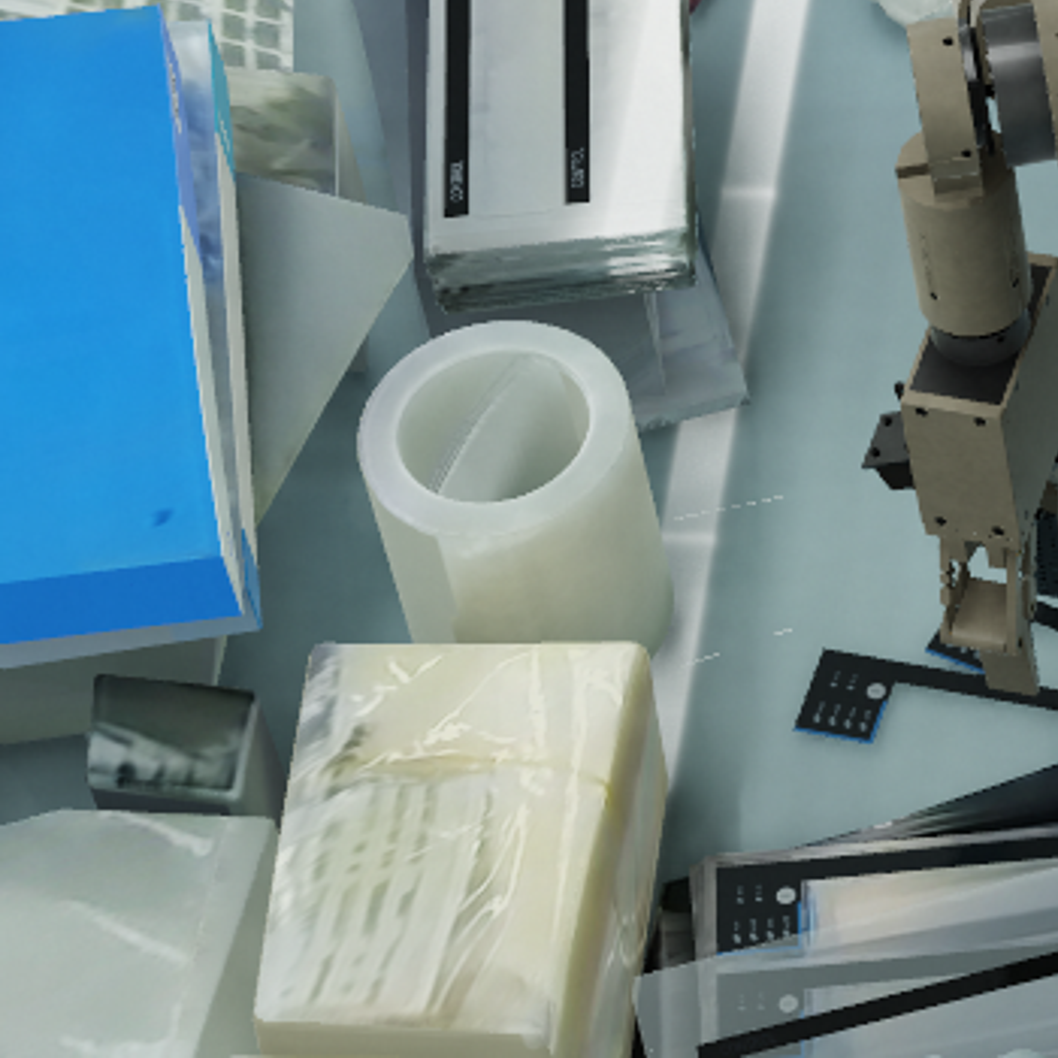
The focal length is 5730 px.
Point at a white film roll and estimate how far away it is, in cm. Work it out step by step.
Location: (548, 421)
Opposite edges: (381, 534), (646, 471)
Apparent size = √((646 - 381)² + (534 - 471)²) = 272 px
Physical size ≈ 11.0 cm
Depth = focal length · physical size / apparent size = 5730 · 11.0 / 272 = 231.7 cm
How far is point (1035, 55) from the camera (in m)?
2.029
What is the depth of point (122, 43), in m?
2.355
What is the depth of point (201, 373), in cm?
223.5
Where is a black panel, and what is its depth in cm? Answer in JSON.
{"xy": [844, 687], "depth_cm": 235.0}
